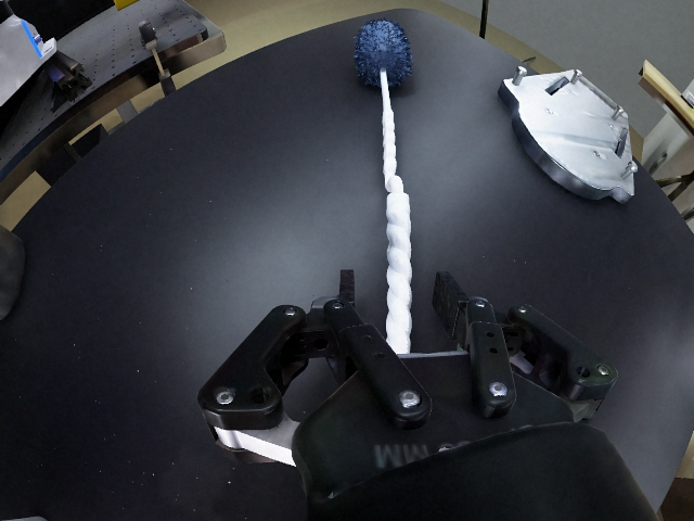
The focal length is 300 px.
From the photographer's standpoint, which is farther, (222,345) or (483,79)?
(483,79)

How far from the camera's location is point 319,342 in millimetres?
117

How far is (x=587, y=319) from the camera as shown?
182mm

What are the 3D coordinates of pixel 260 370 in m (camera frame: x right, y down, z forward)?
(-0.025, 0.032, 0.082)

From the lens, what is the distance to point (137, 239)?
0.650 feet

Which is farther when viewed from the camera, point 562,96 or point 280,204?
point 562,96

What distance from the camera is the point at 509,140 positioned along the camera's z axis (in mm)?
251

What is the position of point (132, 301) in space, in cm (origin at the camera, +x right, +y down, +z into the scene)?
(-15.4, 2.9, 17.9)

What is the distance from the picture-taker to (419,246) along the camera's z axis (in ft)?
0.661

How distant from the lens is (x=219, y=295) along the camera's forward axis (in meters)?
0.184

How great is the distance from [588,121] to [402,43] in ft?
0.782

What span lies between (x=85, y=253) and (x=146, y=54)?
0.839 ft

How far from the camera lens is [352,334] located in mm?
94

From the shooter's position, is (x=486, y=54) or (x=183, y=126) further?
(x=486, y=54)

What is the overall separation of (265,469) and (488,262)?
19.9cm

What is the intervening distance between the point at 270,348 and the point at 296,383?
8.3 centimetres

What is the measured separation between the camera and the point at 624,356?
0.553 ft
